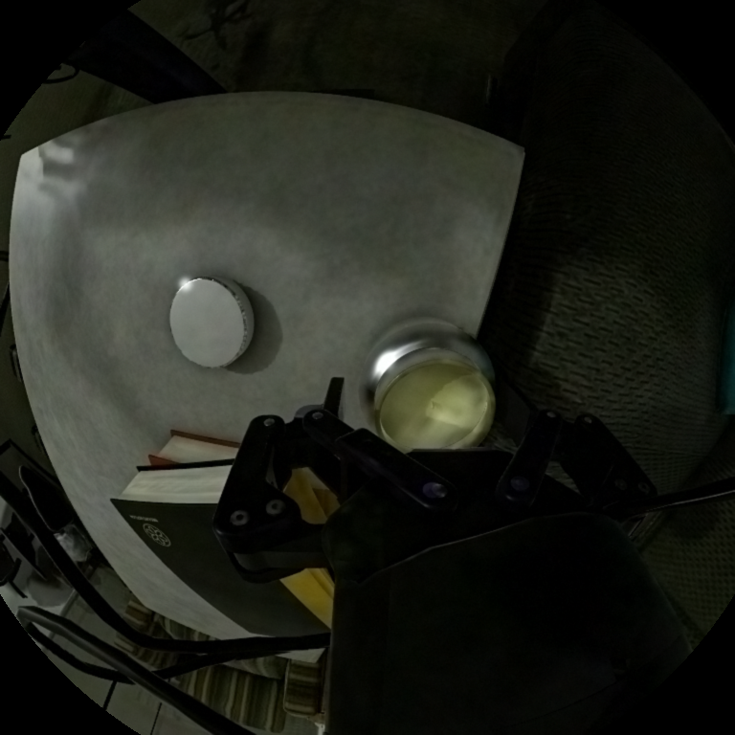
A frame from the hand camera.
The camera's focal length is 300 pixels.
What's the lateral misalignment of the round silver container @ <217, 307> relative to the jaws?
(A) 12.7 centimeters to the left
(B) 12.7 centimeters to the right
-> (A)
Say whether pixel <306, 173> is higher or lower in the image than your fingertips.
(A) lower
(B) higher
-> (B)
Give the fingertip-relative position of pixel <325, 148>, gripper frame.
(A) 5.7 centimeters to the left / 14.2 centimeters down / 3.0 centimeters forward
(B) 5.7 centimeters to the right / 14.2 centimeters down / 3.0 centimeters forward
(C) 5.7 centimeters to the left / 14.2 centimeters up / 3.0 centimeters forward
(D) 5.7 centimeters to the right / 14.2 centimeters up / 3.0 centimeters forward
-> (C)
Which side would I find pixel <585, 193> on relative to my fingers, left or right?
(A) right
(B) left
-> (A)
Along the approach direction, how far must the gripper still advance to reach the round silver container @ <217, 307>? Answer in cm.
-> 1.5 centimeters.
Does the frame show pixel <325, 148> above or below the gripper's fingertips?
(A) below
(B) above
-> (B)
